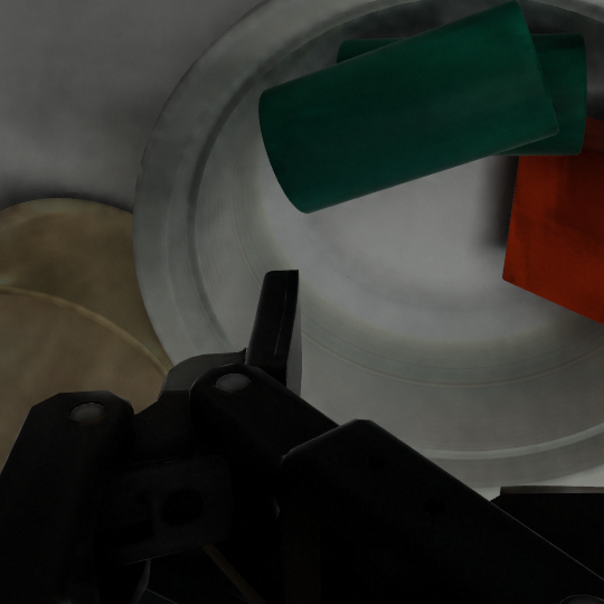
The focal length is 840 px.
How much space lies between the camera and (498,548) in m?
0.080

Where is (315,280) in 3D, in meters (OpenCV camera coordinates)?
(0.004, -0.007, 0.258)

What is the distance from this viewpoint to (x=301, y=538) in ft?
0.324

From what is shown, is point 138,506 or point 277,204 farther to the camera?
point 277,204

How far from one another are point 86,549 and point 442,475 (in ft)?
0.128

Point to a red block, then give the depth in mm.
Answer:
[564,205], 215 mm

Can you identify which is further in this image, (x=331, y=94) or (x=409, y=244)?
(x=409, y=244)

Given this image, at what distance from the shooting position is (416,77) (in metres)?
0.167

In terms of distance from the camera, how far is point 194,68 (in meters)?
0.170

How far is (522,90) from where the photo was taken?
0.162 metres

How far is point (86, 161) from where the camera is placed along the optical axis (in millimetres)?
259

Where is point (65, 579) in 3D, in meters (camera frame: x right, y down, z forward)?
(-0.023, 0.027, 0.087)

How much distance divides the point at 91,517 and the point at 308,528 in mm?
24

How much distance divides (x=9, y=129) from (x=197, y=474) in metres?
0.178

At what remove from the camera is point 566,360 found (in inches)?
9.65

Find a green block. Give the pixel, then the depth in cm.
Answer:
[378, 105], 17.0 cm

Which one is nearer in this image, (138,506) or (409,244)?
(138,506)

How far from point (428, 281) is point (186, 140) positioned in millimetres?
113

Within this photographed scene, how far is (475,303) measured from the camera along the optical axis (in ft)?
0.874
